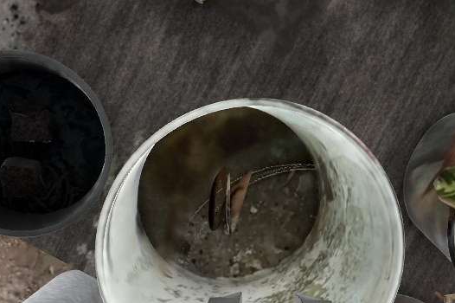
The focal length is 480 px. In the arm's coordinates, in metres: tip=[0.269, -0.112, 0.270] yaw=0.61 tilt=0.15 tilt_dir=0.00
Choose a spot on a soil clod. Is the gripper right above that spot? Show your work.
Soil clod: at (12, 171)
Going straight down, the gripper lands at: (230, 205)
Offset right in the image ≈ -0.185 m
Offset up in the image ≈ 0.039 m
Image right, in the arm's axes = (cos(yaw), sin(yaw)) = (cos(0.61), sin(0.61)) = (0.820, 0.573)
Image up, in the arm's axes = (-sin(yaw), cos(yaw)) = (-0.573, 0.820)
Move = offset right × image right + offset up × image up = -0.185 × (0.820, 0.573) + 0.039 × (-0.573, 0.820) = (-0.174, -0.074) m
Target = tip + move = (0.269, -0.112) + (-0.174, -0.074) = (0.095, -0.186) m
Length of the move = √((-0.174)² + (-0.074)²) = 0.189 m
Lined up (within 0.02 m)? 0.189 ≥ 0.02, so no
